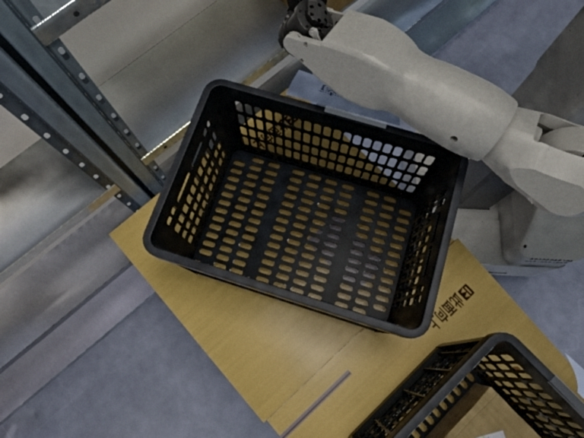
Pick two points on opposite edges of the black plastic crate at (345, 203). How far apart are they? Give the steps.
Actual span ≈ 47.8 cm
Opposite edges: (178, 149), (450, 238)
Apparent span = √((450 − 178)² + (238 − 149)²) = 286 px
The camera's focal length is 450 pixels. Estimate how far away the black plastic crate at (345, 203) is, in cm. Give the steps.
Distance from the camera = focal length × actual span ÷ apparent span = 450 × 47.8 ÷ 286 = 75.2 cm
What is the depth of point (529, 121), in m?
0.61
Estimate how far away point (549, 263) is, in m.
1.44
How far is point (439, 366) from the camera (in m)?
0.84
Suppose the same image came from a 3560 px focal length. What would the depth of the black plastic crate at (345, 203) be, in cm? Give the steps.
Distance from the camera = focal length × actual span ÷ apparent span = 3560 × 47.8 ÷ 286 = 595.0 cm
